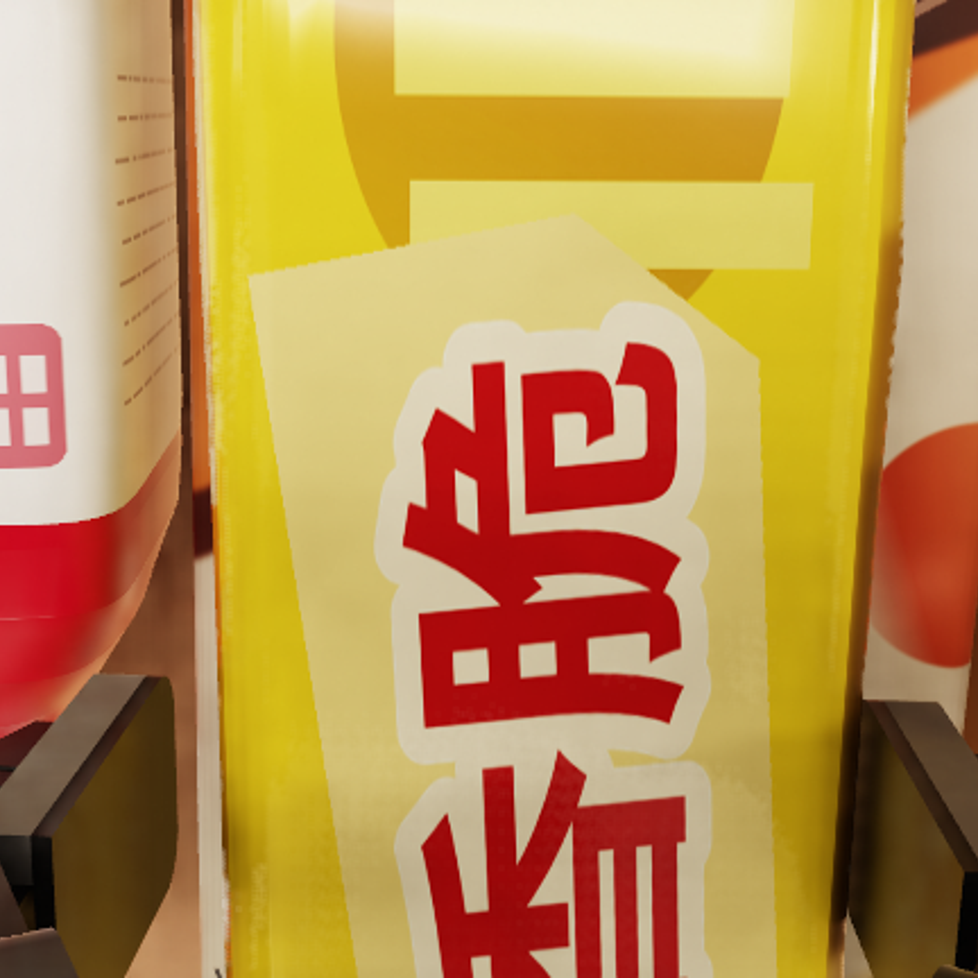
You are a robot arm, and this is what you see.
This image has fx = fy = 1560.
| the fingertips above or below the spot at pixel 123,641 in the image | Below. |
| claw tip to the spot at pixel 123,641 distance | 8.6 cm. |
